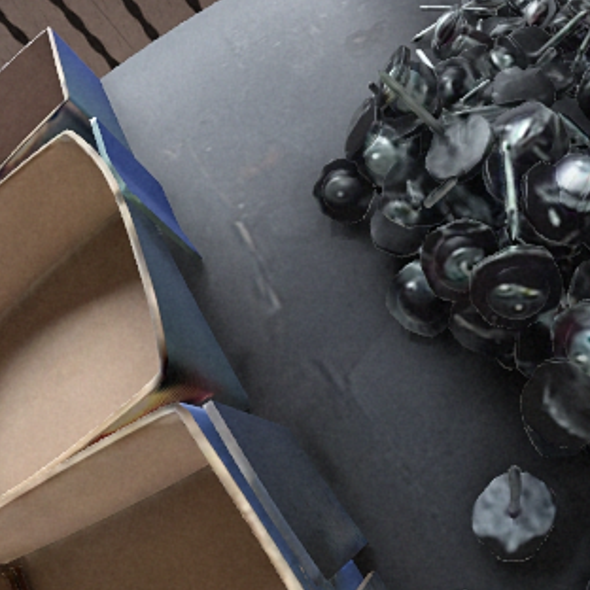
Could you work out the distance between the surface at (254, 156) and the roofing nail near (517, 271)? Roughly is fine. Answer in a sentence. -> My estimate is 15 centimeters.
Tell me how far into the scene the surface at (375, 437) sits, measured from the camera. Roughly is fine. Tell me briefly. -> Close to 16 centimeters.
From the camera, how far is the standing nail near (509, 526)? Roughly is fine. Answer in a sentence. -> The camera is 13 centimeters from the standing nail near (509, 526).
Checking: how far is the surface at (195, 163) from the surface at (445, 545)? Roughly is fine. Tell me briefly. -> ~21 centimeters
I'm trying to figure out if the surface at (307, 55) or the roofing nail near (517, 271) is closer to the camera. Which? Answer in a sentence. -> That would be the roofing nail near (517, 271).
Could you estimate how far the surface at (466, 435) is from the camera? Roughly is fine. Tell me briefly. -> About 15 centimeters.
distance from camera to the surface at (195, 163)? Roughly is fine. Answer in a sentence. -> I'd estimate 24 centimeters.
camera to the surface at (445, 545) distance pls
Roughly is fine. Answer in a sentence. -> It's roughly 14 centimeters from the lens.
